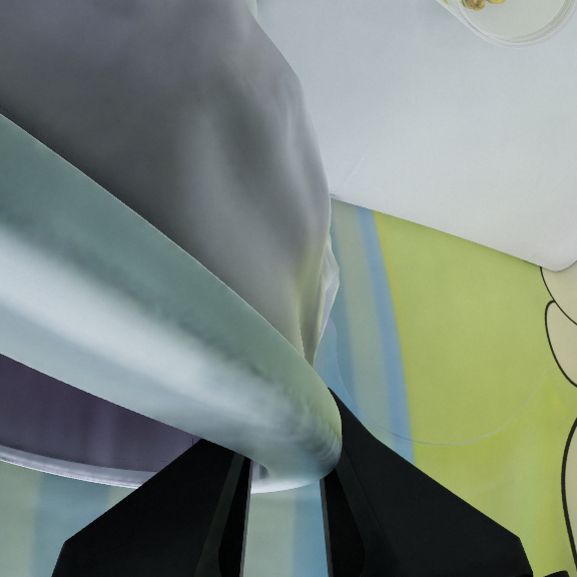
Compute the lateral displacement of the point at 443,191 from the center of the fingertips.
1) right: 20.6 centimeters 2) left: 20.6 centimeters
1) right: 20.6 centimeters
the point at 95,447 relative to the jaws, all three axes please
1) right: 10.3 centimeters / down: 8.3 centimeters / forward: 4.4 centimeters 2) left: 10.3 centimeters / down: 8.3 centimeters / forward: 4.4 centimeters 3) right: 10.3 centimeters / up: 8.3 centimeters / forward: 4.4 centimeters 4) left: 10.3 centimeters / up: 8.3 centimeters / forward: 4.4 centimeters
2) left: 10.3 centimeters / down: 8.3 centimeters / forward: 4.4 centimeters
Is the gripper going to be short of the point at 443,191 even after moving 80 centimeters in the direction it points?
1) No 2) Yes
1) No
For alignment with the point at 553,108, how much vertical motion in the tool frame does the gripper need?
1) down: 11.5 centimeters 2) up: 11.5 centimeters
2) up: 11.5 centimeters
